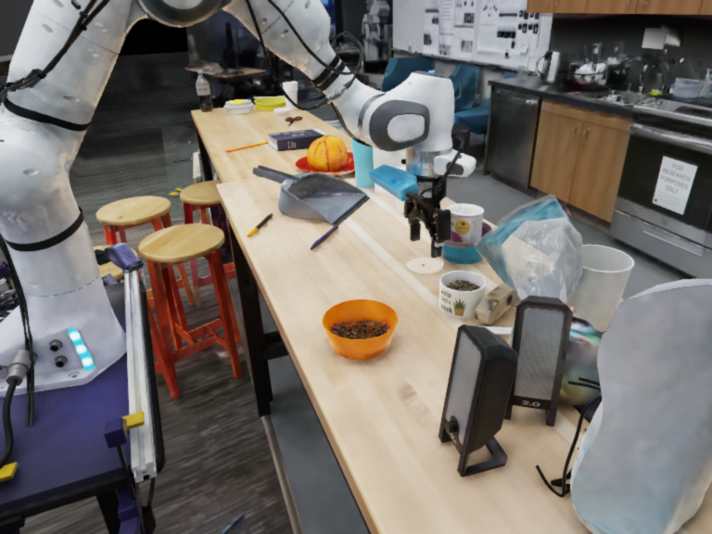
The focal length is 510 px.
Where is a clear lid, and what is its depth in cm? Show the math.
Position in the image: (412, 265)
Edge pixels: (406, 264), (444, 264)
Size in the image = 444 - 406 = 38 px
Real size ≈ 8.0 cm
Depth = focal length × real size / size in the image = 510 × 8.0 / 38 = 107.4 cm
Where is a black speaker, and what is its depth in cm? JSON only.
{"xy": [482, 361], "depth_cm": 52.0}
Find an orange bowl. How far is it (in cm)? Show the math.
Position in the image: (369, 306)
Edge pixels: (324, 330), (394, 330)
Size in the image = 394 - 324 = 70 px
Real size ≈ 10.8 cm
Depth = focal length × real size / size in the image = 510 × 10.8 / 70 = 78.7 cm
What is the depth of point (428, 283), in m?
1.001
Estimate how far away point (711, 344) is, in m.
0.436
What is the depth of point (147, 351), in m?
0.891
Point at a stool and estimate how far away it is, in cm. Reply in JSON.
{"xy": [179, 246], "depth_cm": 200.3}
